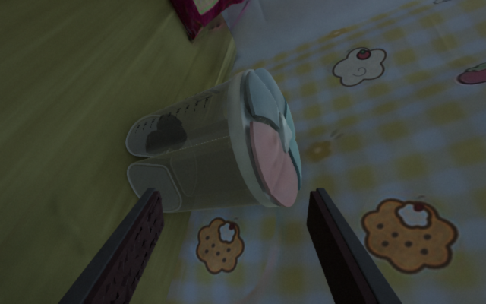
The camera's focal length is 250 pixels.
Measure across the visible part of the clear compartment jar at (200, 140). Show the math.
Actual span ~ 17.2 cm
Edge pixels: (126, 144), (295, 136)
Apparent span = sqrt((295 - 126)**2 + (144 - 136)**2) = 169 px
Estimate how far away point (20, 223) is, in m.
0.17
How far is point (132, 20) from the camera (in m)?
0.30
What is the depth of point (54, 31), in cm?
21.5
